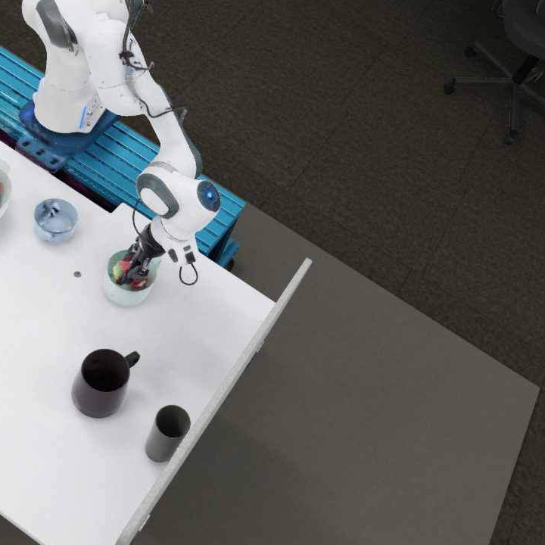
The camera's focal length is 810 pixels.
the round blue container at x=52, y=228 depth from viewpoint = 7 ft
